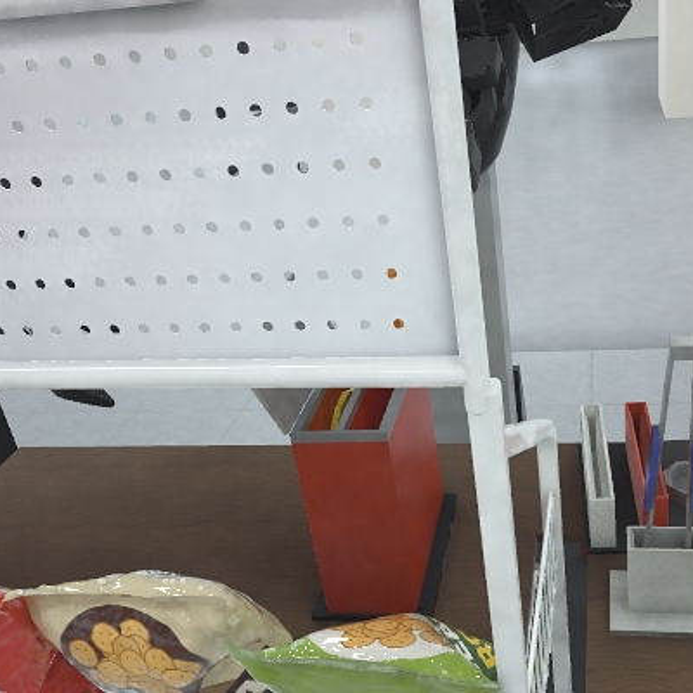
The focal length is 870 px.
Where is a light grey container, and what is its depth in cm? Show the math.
Position in the image: (667, 589)
Edges: (668, 526), (668, 637)
Span in pixels = 637 − 526 = 111 px
Real span ≈ 8.5 cm
Depth = focal length × real span ÷ span in pixels = 870 × 8.5 ÷ 111 = 66.6 cm
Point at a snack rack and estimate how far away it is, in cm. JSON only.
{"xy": [420, 352], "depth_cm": 41.5}
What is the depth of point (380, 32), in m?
0.35
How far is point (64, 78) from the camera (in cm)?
37.9
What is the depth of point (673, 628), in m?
0.69
